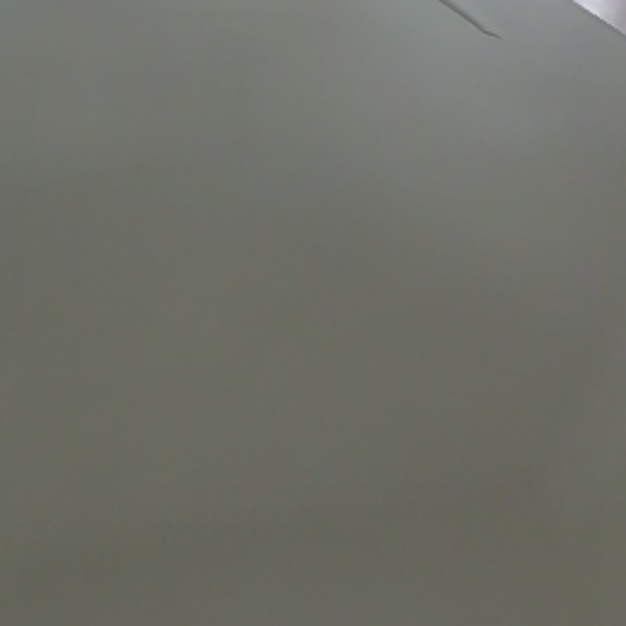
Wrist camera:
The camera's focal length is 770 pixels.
From where this photo was taken, how far away is the point at [348, 113]? 0.364 meters from the camera.
Give an estimate of the distance between the point at [190, 353] and the point at [317, 25]. That's roughly 0.316 meters.
What is the Euclidean distance between the point at [384, 34] and the point at [348, 113]? 0.134 meters
Is it the point at [140, 384] or the point at [384, 34] that's closer to the camera? Closer: the point at [140, 384]
What's the z-distance of the point at [478, 608] from the camera? 0.168 meters.
How far off is the point at [317, 25] from whoever took this picture? Looks like 0.468 meters.
what is distance of the point at [190, 353] to the camera It's 0.223 meters away.
